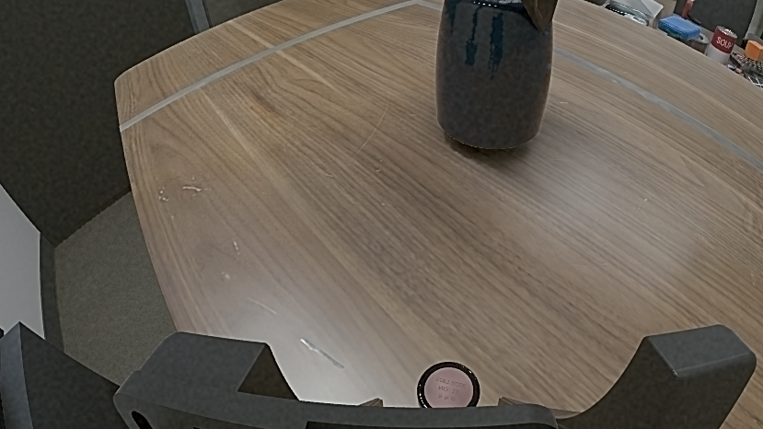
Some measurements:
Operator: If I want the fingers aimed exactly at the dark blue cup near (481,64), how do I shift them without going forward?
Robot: 2.7 cm right; 13.7 cm up
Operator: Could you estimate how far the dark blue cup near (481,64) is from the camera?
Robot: 21.9 cm
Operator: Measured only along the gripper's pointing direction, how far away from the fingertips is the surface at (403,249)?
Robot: 9.6 cm
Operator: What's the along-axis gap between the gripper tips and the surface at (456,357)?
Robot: 3.7 cm
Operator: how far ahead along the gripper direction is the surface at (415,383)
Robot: 2.5 cm
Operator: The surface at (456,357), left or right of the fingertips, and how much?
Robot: 0.9 cm right
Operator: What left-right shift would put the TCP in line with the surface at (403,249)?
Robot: 2.0 cm left
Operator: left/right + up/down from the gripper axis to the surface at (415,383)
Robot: 1.2 cm left; 1.1 cm down
